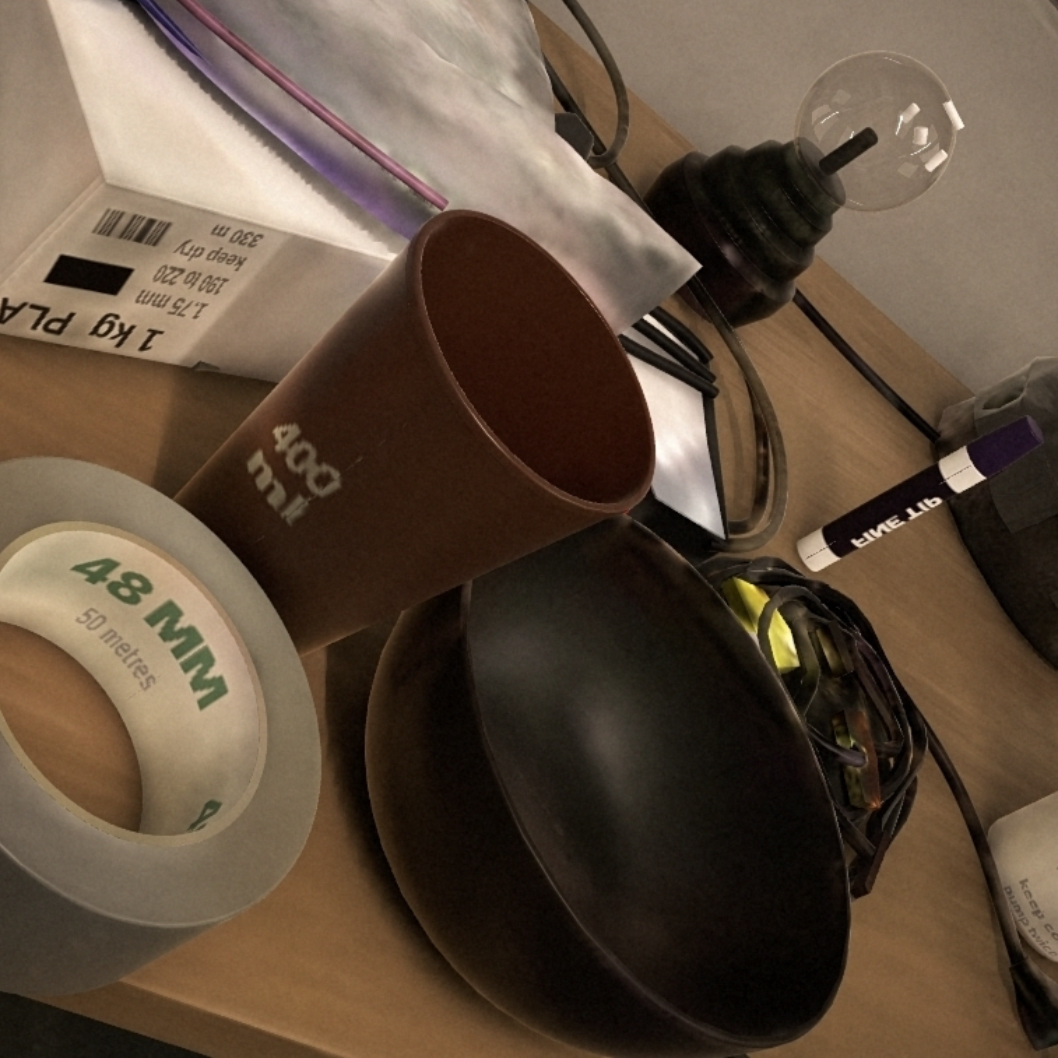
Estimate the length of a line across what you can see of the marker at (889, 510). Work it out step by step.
True size ≈ 12.3 cm
Edge pixels: (802, 561), (1038, 426)
Size in pixels = √((1038 - 802)² + (561 - 426)²) = 272 px
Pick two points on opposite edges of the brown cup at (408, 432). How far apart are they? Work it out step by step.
True size ≈ 7.3 cm
Edge pixels: (327, 331), (512, 561)
Size in pixels = √((512 - 327)² + (561 - 331)²) = 295 px
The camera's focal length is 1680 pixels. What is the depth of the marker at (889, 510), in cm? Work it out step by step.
Depth = focal length × true size / size in pixels = 1680 × 12.3 / 272 = 76.0 cm
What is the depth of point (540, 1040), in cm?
48.9
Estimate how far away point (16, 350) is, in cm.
47.2
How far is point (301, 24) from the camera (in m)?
0.485
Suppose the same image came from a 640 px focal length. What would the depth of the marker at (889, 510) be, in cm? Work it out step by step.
Depth = focal length × true size / size in pixels = 640 × 12.3 / 272 = 28.9 cm
